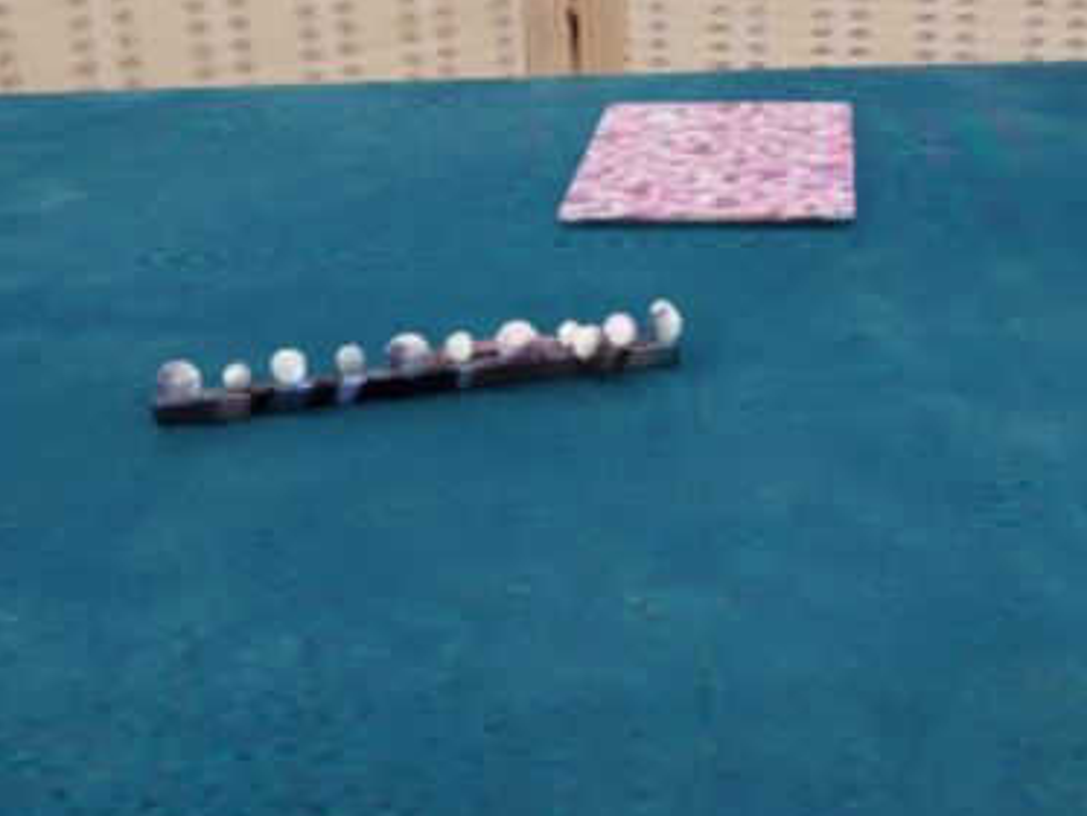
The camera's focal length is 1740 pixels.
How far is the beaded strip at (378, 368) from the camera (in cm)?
25.6
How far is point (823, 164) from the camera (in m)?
0.364
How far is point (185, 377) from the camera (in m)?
0.249
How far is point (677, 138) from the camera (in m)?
0.385
